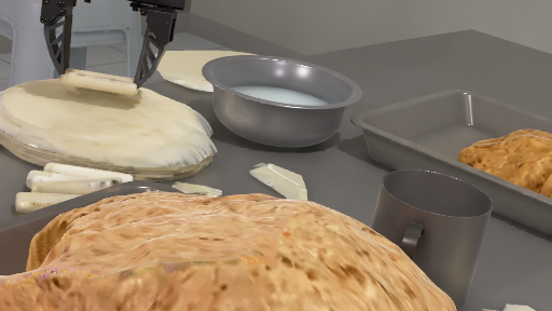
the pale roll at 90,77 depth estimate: 94.9cm
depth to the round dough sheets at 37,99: 95.7cm
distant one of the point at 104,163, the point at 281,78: the point at 281,78
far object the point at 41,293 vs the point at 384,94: the point at 384,94
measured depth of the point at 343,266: 48.0cm
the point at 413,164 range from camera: 101.7cm
